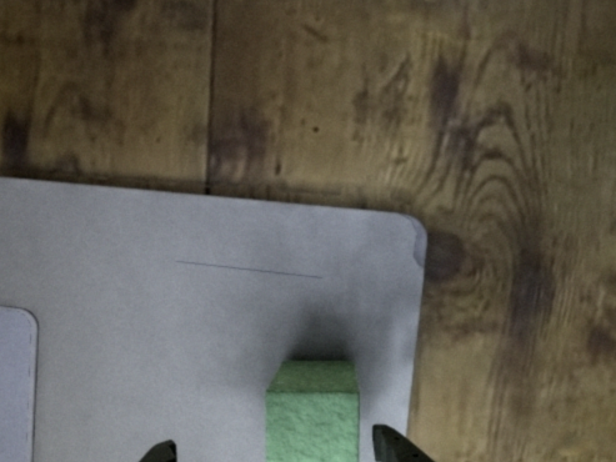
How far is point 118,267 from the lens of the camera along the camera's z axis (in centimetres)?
14.7

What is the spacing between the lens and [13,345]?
5.81 inches

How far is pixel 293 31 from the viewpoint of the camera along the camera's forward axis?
0.163 meters

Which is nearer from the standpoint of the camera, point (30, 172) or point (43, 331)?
point (43, 331)

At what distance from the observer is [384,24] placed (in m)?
0.159

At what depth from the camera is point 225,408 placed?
0.134m

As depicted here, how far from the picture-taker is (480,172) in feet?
0.477

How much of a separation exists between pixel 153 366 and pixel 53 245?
7.2 centimetres

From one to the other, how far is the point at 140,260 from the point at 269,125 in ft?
0.287

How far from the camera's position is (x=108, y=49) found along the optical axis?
6.79 inches

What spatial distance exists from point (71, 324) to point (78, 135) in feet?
0.300

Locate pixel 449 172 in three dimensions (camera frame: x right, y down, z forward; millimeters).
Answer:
(70, -25, 147)

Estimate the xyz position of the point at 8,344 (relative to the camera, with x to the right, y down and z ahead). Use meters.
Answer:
(-0.138, 0.056, 0.148)

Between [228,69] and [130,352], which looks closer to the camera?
[130,352]

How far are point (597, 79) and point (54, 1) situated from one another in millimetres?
260

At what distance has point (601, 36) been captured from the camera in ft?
0.480
